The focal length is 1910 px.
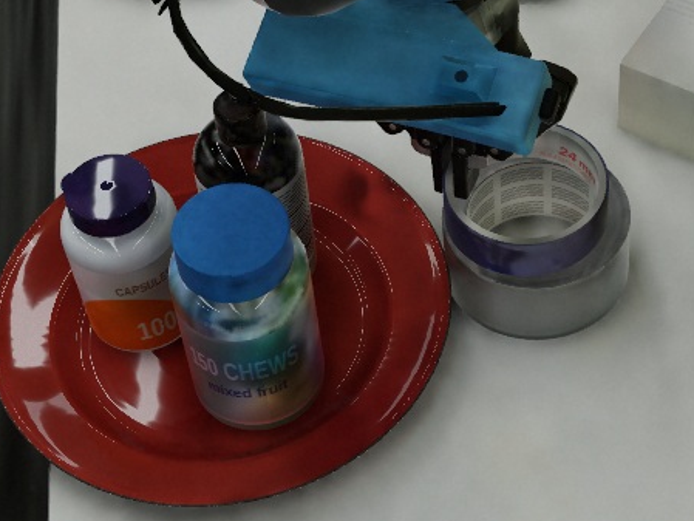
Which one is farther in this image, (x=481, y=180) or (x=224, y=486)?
(x=481, y=180)

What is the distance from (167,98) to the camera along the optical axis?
1.197 meters

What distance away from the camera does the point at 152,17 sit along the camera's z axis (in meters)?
1.243

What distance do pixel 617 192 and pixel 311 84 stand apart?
0.271 meters

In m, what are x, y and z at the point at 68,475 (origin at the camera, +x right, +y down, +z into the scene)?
(-0.149, 0.115, 1.031)

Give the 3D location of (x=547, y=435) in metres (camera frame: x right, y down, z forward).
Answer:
(0.107, 0.093, 1.020)

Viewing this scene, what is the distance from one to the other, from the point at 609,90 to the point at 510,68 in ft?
1.171

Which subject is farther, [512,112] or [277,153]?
[277,153]

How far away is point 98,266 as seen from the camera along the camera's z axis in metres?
1.010

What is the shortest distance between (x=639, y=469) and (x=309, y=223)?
22.6cm

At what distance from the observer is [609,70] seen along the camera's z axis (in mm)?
1179

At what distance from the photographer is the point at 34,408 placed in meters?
1.036

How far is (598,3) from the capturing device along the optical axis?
121.6 centimetres

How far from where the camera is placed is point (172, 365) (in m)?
1.064

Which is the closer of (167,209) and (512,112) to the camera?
(512,112)

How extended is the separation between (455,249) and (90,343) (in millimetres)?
214

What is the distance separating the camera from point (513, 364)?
1050mm
